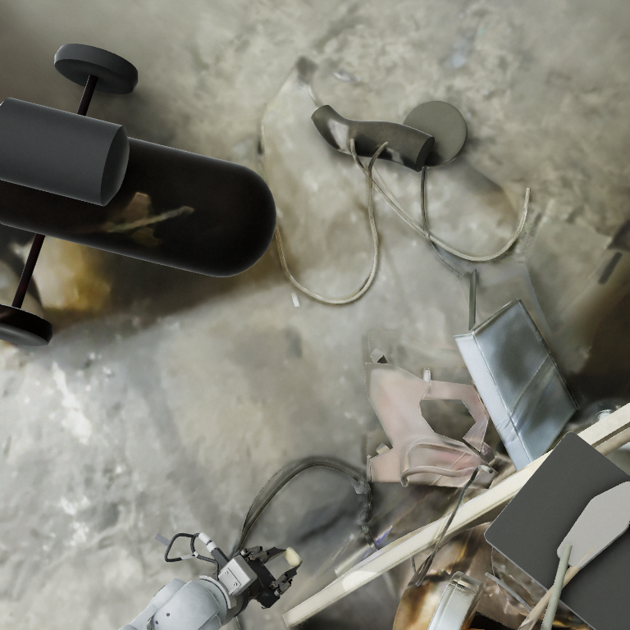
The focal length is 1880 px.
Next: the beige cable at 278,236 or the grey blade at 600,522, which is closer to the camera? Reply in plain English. Pretty sure it's the grey blade.
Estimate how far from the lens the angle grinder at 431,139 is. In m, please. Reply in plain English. Somewhere near 3.07 m.
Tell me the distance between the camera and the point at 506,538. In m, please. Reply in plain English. 2.21 m or so.
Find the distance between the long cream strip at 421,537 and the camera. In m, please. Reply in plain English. Roughly 2.73 m from the viewpoint.
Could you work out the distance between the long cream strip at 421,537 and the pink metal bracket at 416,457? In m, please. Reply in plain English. I'd say 0.21 m.
